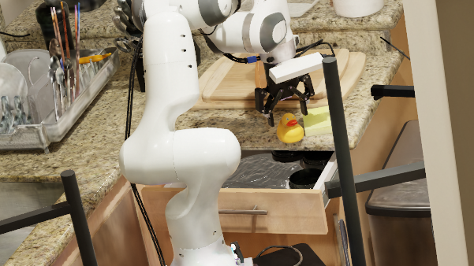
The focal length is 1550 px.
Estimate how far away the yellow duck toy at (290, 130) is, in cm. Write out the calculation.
True span: about 7.3 cm
Edge pixels: (290, 113), (290, 143)
Apparent span = 143 - 113 = 30 px
Distance from the camera = focal length * true span / apparent span = 1550 * 7.3 / 30 = 377.2 cm
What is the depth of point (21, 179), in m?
3.940
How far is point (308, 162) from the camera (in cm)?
393.0
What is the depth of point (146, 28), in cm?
318.5
